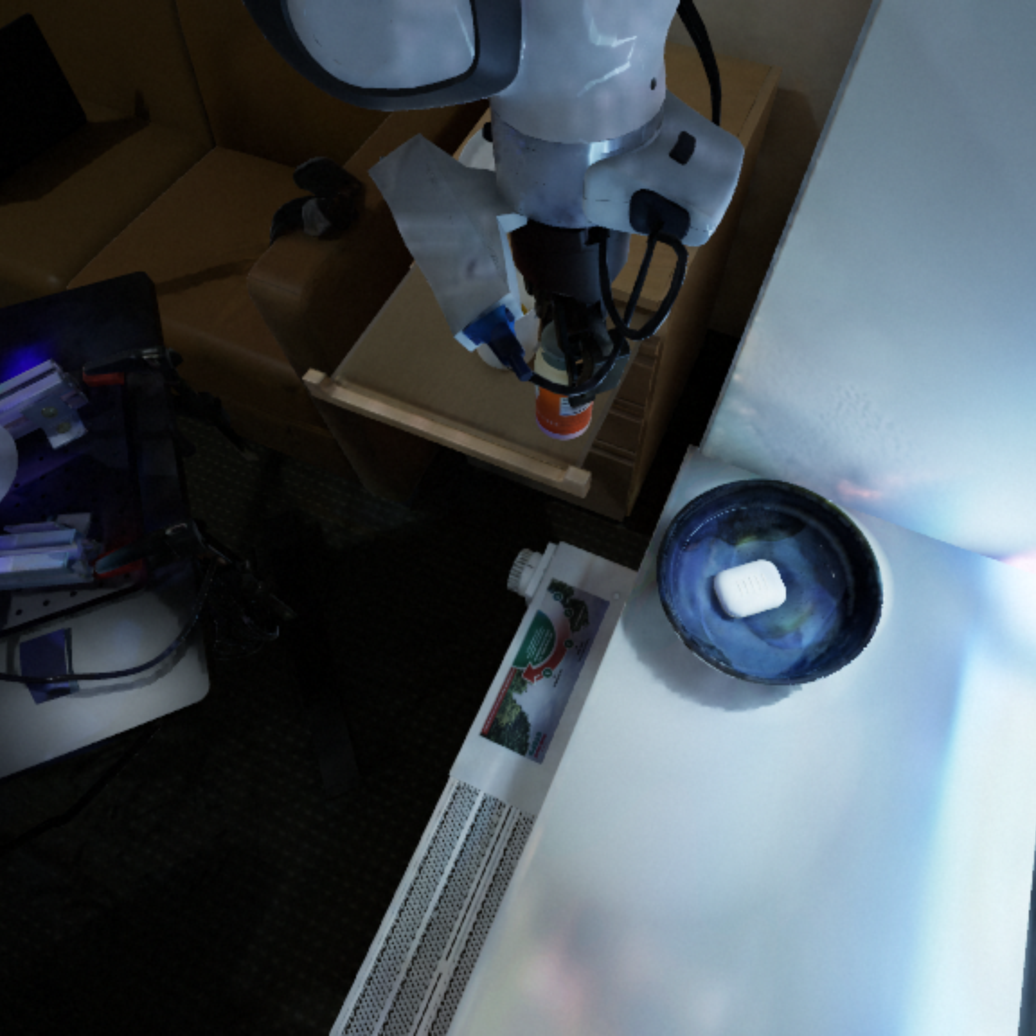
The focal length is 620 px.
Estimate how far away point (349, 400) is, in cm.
77.5
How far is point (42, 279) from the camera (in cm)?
120.0
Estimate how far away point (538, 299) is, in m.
0.442
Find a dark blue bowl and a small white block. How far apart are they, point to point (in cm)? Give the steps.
Dark blue bowl: pixel (839, 567), depth: about 56.6 cm
Small white block: pixel (765, 589), depth: about 55.5 cm
Difference in the image plane: about 7.3 cm
Depth difference = 56.6 - 55.5 = 1.1 cm
Distance = sqrt(difference in the image plane^2 + depth difference^2) = sqrt(7.3^2 + 1.1^2) = 7.4 cm
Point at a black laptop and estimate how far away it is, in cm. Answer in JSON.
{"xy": [13, 98], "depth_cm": 121.1}
